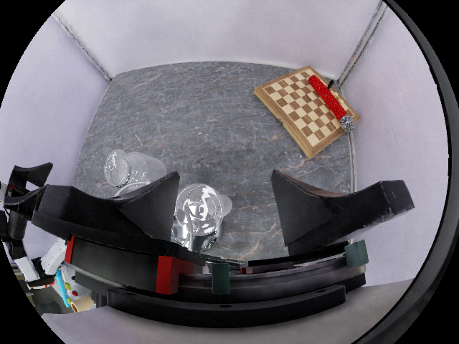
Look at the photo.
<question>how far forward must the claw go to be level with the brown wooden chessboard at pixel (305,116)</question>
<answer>312 millimetres.</answer>
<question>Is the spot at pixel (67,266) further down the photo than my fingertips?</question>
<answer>Yes.</answer>
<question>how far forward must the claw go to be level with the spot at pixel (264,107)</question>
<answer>374 millimetres.</answer>
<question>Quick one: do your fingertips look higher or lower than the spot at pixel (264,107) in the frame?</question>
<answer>Lower.</answer>
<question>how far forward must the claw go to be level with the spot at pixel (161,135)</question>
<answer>313 millimetres.</answer>
